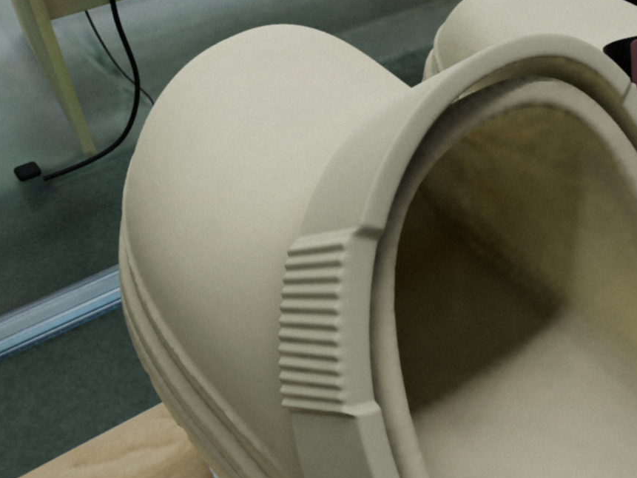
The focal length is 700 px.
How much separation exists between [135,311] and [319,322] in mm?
99

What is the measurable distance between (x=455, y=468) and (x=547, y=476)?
0.020 meters

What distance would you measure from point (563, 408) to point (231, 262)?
0.083 m

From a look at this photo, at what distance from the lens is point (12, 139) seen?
63.76 inches

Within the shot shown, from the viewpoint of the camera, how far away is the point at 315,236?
12.2 centimetres

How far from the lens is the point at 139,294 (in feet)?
0.634

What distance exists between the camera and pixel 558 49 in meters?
0.129

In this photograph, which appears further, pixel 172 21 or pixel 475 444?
pixel 172 21

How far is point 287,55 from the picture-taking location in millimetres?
205

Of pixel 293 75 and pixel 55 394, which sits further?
pixel 55 394

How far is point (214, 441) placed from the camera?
172mm

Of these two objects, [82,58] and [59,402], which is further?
[82,58]

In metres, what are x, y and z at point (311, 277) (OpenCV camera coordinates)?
(-0.001, 0.006, 0.117)

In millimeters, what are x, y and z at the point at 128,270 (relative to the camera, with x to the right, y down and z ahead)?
(-56, 9, 205)

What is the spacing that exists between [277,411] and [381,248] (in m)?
0.044

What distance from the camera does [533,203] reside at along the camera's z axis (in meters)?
0.173

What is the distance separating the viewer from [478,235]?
0.668 ft

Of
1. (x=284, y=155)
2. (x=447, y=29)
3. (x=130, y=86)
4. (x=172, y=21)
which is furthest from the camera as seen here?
(x=172, y=21)

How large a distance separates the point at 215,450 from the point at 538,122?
11.0 centimetres

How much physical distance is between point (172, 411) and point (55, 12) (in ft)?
4.359

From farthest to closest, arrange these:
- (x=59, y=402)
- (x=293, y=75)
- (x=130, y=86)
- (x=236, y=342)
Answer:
(x=130, y=86) → (x=59, y=402) → (x=293, y=75) → (x=236, y=342)

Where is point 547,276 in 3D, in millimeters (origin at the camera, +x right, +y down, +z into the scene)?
(58, 10, 180)

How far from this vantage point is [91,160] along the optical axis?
1529mm
